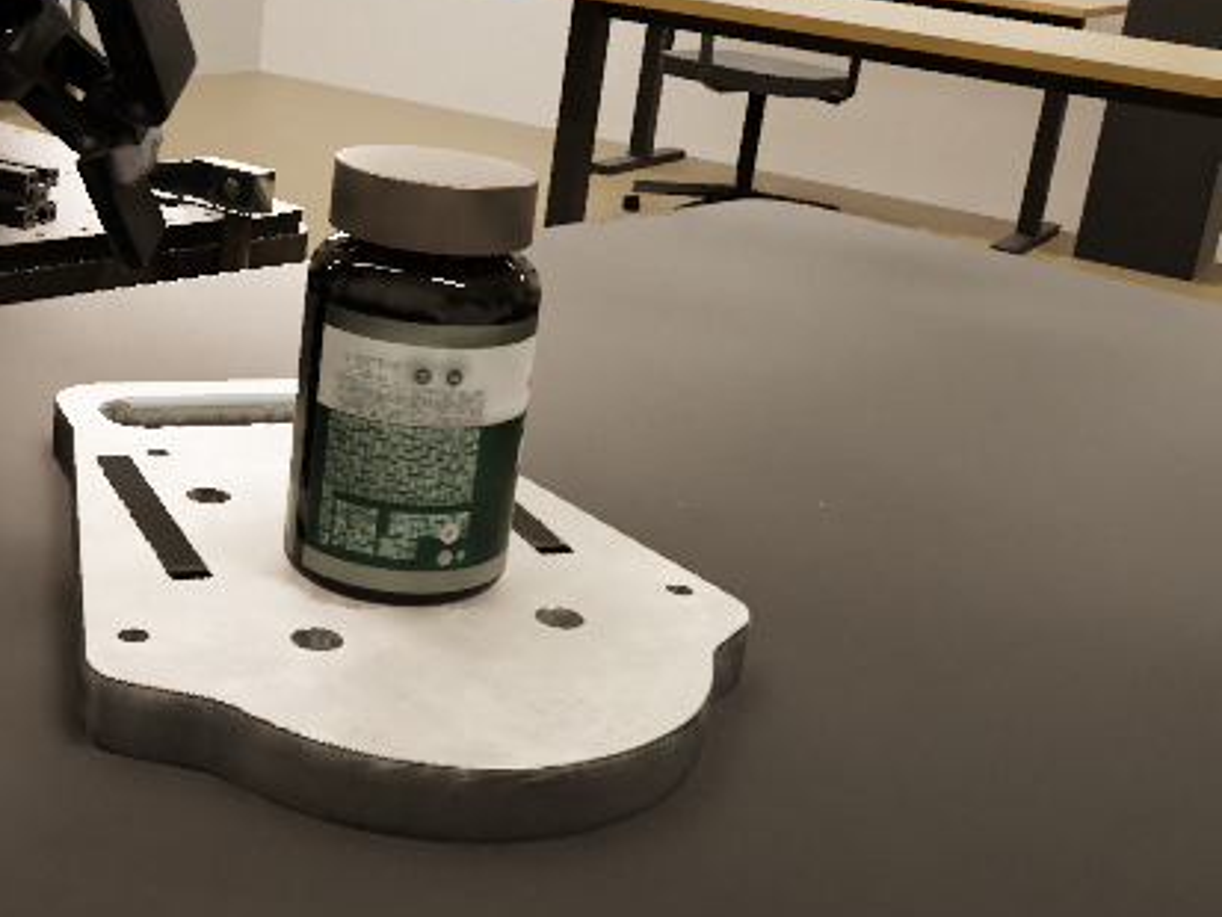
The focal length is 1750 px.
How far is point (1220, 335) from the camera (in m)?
1.004
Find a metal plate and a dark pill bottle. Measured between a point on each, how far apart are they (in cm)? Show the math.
Metal plate: pixel (596, 622), depth ~ 47.7 cm
Dark pill bottle: pixel (365, 415), depth ~ 45.4 cm
Offset in the image plane ~ 8.4 cm
Depth offset = 47.7 - 45.4 = 2.3 cm
Straight-line distance = sqrt(offset in the image plane**2 + depth offset**2) = sqrt(8.4**2 + 2.3**2) = 8.7 cm
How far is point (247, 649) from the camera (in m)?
0.438
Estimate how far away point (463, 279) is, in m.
0.447
